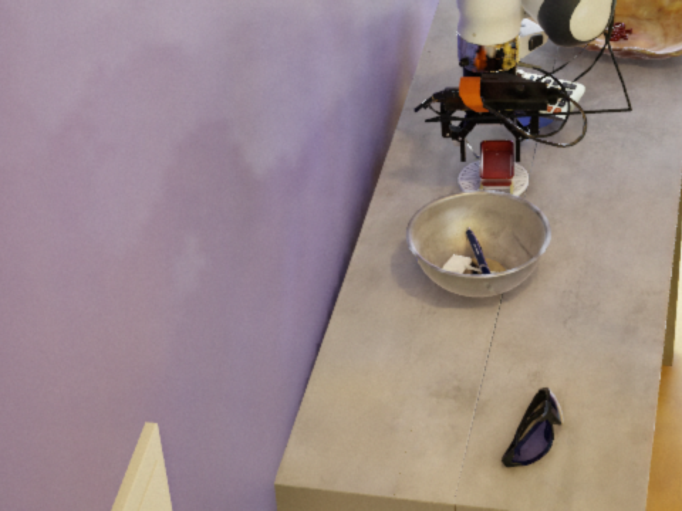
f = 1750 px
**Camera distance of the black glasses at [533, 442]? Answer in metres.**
about 2.13 meters

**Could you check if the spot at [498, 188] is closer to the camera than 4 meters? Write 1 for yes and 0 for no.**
1

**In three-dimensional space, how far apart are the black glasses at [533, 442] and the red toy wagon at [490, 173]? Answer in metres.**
about 0.56 meters

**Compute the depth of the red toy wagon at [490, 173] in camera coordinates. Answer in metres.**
about 2.57 meters

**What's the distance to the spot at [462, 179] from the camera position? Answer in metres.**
about 2.61 meters

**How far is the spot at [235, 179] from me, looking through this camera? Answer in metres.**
about 1.84 meters

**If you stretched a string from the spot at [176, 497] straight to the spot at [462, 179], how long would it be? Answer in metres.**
about 1.04 meters

